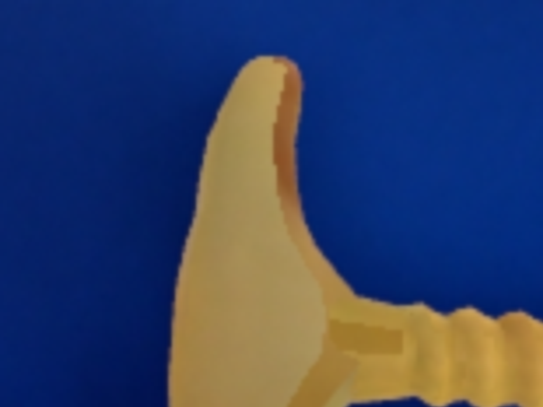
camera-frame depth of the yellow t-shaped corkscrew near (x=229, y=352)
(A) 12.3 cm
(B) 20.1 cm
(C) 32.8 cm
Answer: A
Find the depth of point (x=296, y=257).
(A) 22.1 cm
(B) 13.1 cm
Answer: B
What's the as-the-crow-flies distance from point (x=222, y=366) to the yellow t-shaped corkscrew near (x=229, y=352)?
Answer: 0.2 cm
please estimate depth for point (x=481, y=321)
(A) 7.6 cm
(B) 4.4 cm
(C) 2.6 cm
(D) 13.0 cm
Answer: D
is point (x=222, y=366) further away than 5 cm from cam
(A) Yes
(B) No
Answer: A
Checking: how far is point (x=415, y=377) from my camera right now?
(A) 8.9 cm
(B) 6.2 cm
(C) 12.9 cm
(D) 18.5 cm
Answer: C
